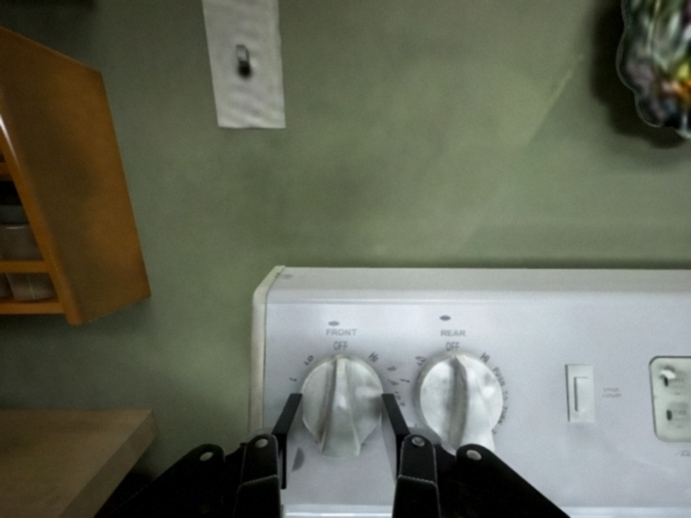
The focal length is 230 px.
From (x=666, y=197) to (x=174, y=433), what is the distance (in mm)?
709

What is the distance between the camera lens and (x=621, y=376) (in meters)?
0.149

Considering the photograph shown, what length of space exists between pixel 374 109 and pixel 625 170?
0.282m

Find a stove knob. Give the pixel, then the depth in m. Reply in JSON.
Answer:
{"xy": [329, 384], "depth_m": 0.140}

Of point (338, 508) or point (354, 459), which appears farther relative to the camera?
point (338, 508)

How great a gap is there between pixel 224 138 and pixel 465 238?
0.946ft

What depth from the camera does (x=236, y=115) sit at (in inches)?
9.31

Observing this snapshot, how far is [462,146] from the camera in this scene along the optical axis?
0.248m

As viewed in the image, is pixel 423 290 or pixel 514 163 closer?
pixel 423 290

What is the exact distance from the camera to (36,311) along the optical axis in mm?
234

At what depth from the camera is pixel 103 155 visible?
0.760 feet

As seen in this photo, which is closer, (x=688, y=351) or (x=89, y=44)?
(x=688, y=351)

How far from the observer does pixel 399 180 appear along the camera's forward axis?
0.842 feet

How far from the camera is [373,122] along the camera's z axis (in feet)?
0.791

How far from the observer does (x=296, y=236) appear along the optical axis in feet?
0.896

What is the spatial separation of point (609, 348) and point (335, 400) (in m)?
0.179

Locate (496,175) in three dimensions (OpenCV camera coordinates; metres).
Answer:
(0.165, -0.091, 0.256)

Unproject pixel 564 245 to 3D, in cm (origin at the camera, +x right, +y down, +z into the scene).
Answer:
(26.0, -1.7, 27.7)
